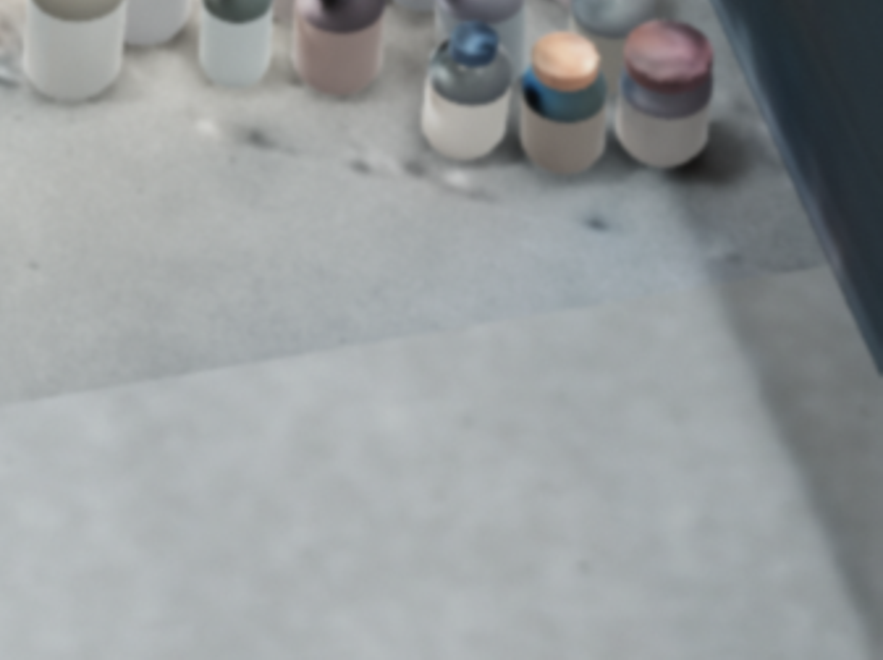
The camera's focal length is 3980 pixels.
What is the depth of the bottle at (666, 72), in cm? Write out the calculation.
Physical size: about 14.1 cm
Opposite edges: (658, 167), (671, 21)
Size in pixels = sqrt((671 - 658)^2 + (167 - 21)^2) = 147 px
Distance from the camera = focal length * physical size / size in pixels = 3980 * 14.1 / 147 = 381.8 cm
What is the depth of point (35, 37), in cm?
369.7
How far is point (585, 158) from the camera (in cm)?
364.5
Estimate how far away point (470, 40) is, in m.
3.611
